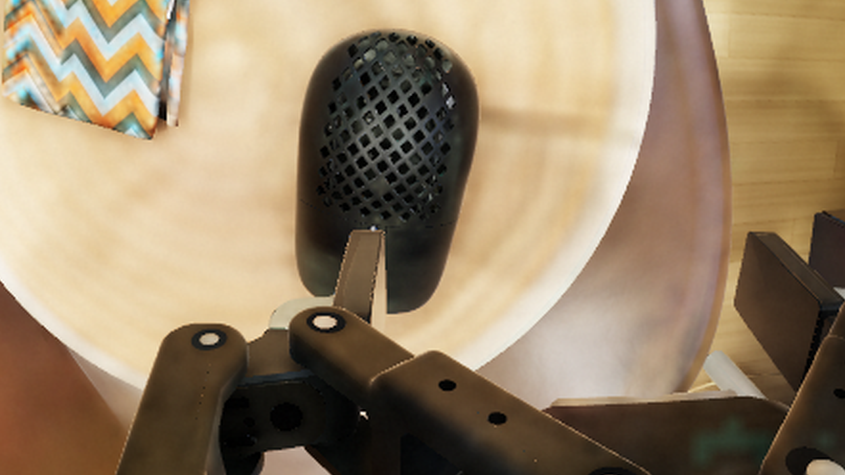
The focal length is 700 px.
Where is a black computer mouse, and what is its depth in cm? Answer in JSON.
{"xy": [376, 92], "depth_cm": 24.4}
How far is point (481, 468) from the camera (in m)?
0.078
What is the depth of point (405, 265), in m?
0.261
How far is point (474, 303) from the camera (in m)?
0.300
